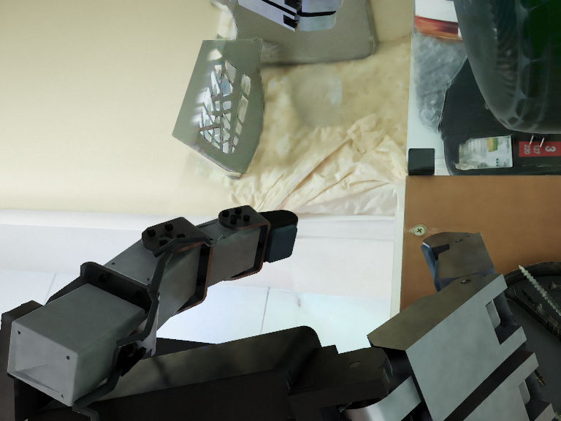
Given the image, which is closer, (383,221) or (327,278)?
(383,221)

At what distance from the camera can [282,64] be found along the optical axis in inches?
57.25

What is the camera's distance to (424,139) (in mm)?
1025

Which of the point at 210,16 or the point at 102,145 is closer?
the point at 102,145

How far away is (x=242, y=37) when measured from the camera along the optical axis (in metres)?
1.521

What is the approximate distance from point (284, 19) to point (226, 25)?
1257mm

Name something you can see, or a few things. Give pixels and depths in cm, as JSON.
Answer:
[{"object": "black screw", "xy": [511, 291], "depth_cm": 30.0}, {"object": "grey bubble wrap", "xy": [430, 59], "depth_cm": 110.5}, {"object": "grey plastic chair", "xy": [346, 32], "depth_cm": 142.5}, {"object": "silver screw", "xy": [541, 289], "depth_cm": 29.1}]

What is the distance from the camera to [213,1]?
1.646 meters

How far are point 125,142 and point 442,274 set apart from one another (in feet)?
4.525

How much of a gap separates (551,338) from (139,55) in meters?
1.596

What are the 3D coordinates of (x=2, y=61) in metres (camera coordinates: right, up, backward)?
(-1.017, 0.544, -1.814)

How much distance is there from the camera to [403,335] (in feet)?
0.525

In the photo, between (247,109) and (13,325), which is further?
(247,109)

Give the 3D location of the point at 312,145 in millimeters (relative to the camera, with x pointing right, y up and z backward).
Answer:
(82, 169, -1280)

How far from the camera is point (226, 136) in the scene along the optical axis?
137.3cm

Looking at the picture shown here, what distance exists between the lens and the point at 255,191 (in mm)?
1277

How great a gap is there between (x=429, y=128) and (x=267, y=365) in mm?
956

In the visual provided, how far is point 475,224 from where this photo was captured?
33.8cm
